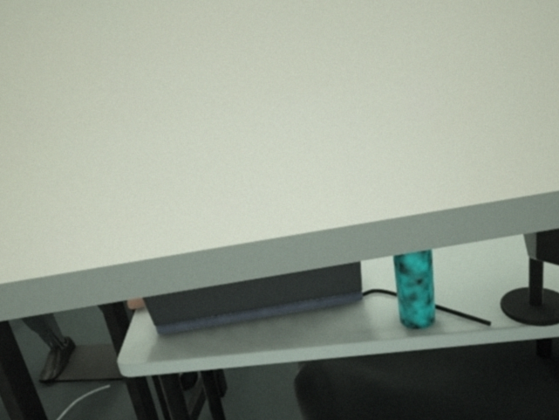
the teal bottle located at [413, 291] distance from lens - 0.643 metres
pixel [401, 416] observed depth - 0.902 metres
farther one between pixel [27, 372] and pixel [64, 329] - Pixel [64, 329]
spatial distance the teal bottle located at [413, 291] to pixel [285, 320] - 0.179 metres
